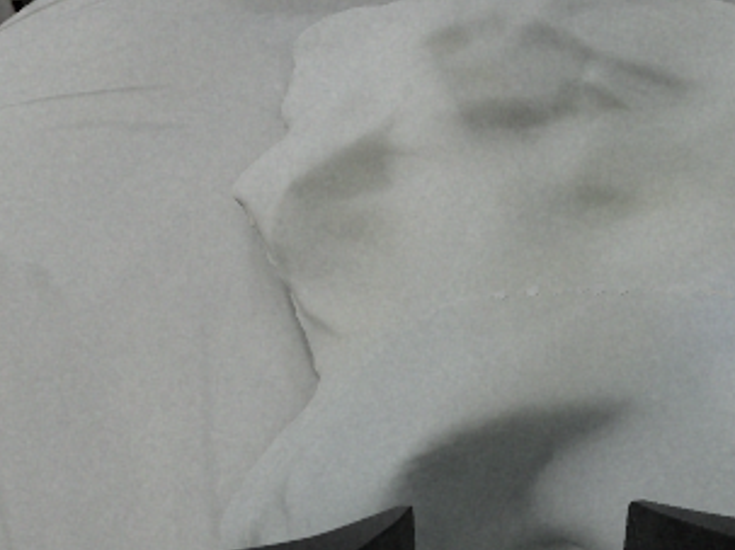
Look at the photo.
<question>Using depth, how far is point [117, 178] from point [171, 224]? Answer in a sentence.</question>
<answer>Measured point to point, point [117, 178] and point [171, 224] are 10.3 cm apart.</answer>
<question>Say the depth of point [171, 224]. Tell me briefly.</question>
<answer>The camera depth at point [171, 224] is 43.5 cm.</answer>
<question>Depth reading at point [117, 178]? Answer in a sentence.</question>
<answer>From where the picture was taken, point [117, 178] is about 48.9 cm away.</answer>
<question>camera to point [151, 132] distance pls
Tell me briefly.</question>
<answer>The picture puts point [151, 132] at a depth of 53.4 cm.</answer>
<question>distance camera point [549, 287]
Answer in a sentence.</question>
<answer>Seen from the camera, point [549, 287] lies at a depth of 21.8 cm.</answer>
<question>how about point [289, 173], is it farther than 60 cm from the camera</question>
<answer>No.</answer>
